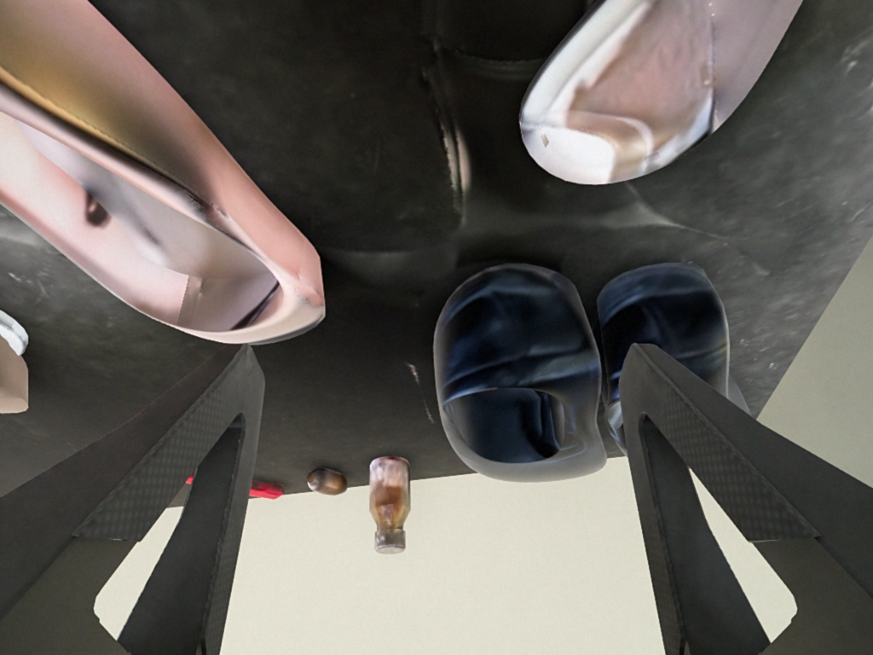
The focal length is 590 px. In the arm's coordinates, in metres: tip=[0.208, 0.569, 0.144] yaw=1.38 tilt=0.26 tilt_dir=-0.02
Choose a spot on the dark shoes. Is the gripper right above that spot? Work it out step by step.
Dark shoes: at (541, 413)
Spot straight below the gripper: (420, 22)
Offset right in the image ≈ 0.077 m
Offset up in the image ≈ -0.263 m
Image right, in the arm's axes = (cos(yaw), sin(yaw)) = (cos(1.38), sin(1.38)) = (0.190, 0.982)
Image up, in the arm's axes = (-sin(yaw), cos(yaw)) = (-0.982, 0.190)
Move = offset right · image right + offset up · image up = 0.077 · (0.190, 0.982) + (-0.263) · (-0.982, 0.190) = (0.273, 0.026) m
Target = tip + move = (0.208, 0.569) + (0.273, 0.026) = (0.481, 0.595) m
Length of the move = √(0.273² + 0.026²) = 0.274 m
Lined up (within 0.02 m)? 0.274 ≥ 0.02, so no
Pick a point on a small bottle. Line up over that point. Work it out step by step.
Small bottle: at (397, 509)
Spot straight below the gripper: (420, 22)
Offset right in the image ≈ -0.031 m
Offset up in the image ≈ -0.396 m
Image right, in the arm's axes = (cos(yaw), sin(yaw)) = (cos(1.38), sin(1.38)) = (0.190, 0.982)
Image up, in the arm's axes = (-sin(yaw), cos(yaw)) = (-0.982, 0.190)
Move = offset right · image right + offset up · image up = -0.031 · (0.190, 0.982) + (-0.396) · (-0.982, 0.190) = (0.383, -0.106) m
Target = tip + move = (0.208, 0.569) + (0.383, -0.106) = (0.591, 0.463) m
Length of the move = √(0.383² + (-0.106)²) = 0.397 m
Lined up to begin with (within 0.02 m)? 0.397 ≥ 0.02, so no
